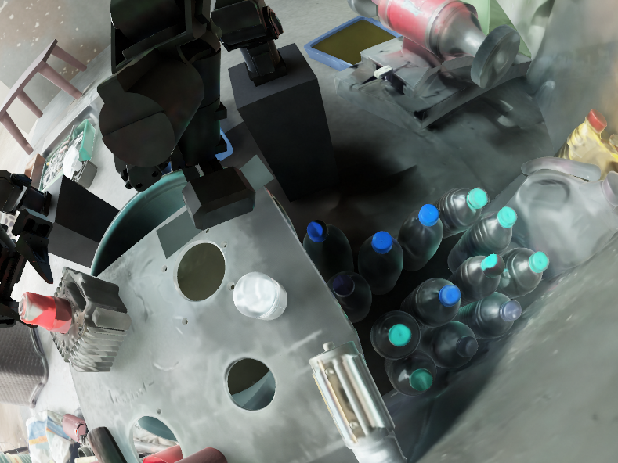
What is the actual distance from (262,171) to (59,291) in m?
0.348

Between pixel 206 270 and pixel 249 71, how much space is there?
0.406 meters

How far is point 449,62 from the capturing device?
27.05 inches

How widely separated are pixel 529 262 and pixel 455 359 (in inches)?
7.33

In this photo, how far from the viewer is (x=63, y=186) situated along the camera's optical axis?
1.689 feet

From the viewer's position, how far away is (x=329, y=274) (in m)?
0.499

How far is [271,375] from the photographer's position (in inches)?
14.15

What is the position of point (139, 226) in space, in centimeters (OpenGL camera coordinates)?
(-37.9, 1.6, -56.3)

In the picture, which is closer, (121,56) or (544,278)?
(121,56)

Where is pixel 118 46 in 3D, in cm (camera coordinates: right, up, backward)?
(-14.8, 14.6, -15.7)

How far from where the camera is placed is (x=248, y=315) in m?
0.261

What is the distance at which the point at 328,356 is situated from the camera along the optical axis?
229mm

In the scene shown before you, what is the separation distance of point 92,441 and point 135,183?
0.367 metres

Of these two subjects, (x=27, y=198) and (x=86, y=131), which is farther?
(x=86, y=131)

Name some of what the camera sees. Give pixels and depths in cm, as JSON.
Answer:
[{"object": "red cylindrical machine", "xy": [454, 23], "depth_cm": 48.4}, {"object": "red cylinder", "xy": [59, 321], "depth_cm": 25.4}, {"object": "grey textured panel", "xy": [22, 356], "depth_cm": 66.0}, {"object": "dark plastic bottle", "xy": [474, 284], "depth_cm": 37.7}]

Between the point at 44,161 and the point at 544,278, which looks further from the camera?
the point at 44,161

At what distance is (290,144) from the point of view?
21.75 inches

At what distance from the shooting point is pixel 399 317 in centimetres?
37.6
